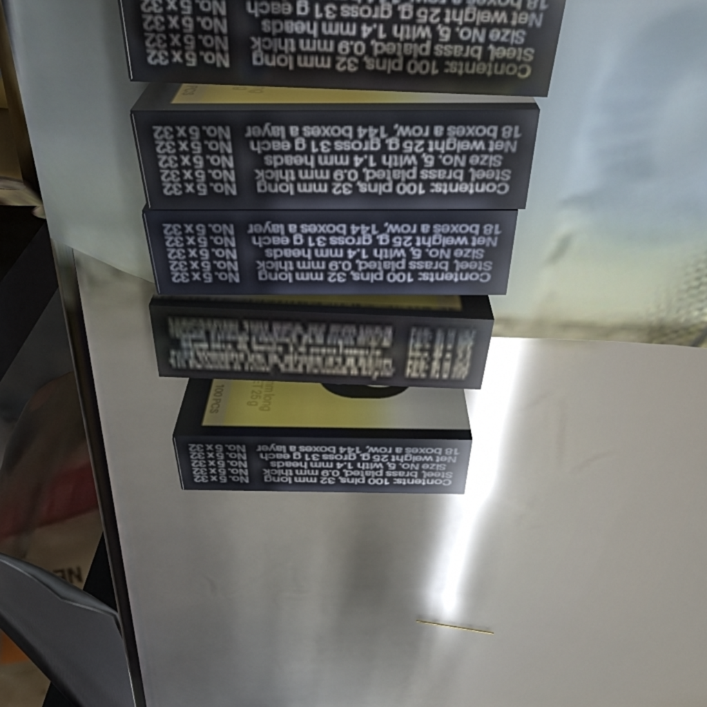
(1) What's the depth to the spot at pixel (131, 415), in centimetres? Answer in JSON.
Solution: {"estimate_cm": 22.8}
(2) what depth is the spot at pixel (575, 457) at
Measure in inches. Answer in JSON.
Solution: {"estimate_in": 9.3}
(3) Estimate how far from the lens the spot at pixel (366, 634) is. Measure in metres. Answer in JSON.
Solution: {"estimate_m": 0.298}
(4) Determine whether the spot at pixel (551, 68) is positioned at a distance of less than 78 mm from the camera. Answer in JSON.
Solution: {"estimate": false}
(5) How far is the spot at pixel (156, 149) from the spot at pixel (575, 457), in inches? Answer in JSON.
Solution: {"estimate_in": 6.6}
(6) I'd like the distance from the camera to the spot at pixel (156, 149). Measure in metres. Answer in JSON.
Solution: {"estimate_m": 0.124}
